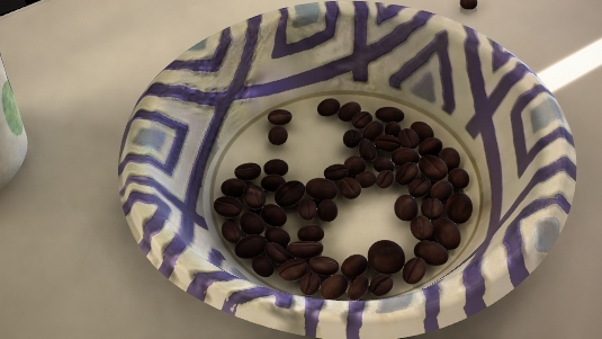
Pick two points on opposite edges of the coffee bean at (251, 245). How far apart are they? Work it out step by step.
Physical size ≈ 1.2 cm
Edge pixels: (235, 254), (265, 239)
Size in pixels = √((265 − 235)² + (254 − 239)²) = 34 px
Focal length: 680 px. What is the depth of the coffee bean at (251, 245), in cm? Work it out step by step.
Depth = focal length × physical size / size in pixels = 680 × 1.2 / 34 = 24.0 cm
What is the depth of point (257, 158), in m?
0.272
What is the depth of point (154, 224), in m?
0.209
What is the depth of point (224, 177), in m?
0.265
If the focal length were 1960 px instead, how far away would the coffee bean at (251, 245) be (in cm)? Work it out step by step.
Depth = focal length × physical size / size in pixels = 1960 × 1.2 / 34 = 69.2 cm
